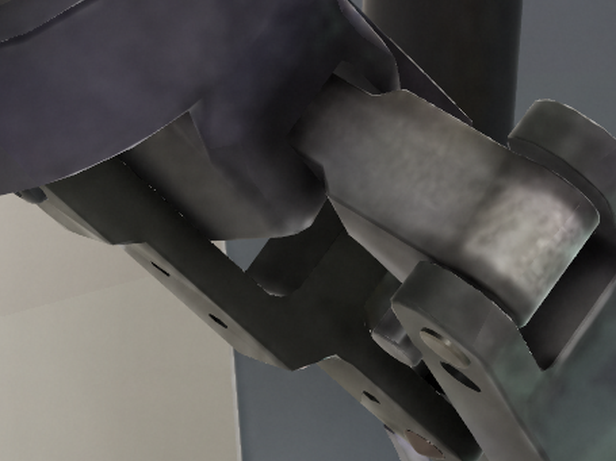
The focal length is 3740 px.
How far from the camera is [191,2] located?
329 mm

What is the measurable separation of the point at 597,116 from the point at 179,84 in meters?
0.53

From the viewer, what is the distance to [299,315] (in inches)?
15.29

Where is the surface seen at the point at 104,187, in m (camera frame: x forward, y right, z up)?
(0.375, -0.020, 0.004)

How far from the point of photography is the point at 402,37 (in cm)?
73.2

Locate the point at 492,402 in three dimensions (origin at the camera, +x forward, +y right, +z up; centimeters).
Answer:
(36.0, 1.8, -1.7)

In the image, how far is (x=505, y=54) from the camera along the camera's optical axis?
0.74m

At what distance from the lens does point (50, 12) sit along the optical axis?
1.033 feet

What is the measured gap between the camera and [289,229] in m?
0.36

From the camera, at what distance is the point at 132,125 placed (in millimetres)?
340

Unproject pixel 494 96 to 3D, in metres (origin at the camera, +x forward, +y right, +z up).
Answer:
(0.747, 0.037, 0.027)

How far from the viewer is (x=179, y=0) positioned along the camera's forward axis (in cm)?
32.7

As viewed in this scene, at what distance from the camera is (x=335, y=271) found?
39.0 centimetres
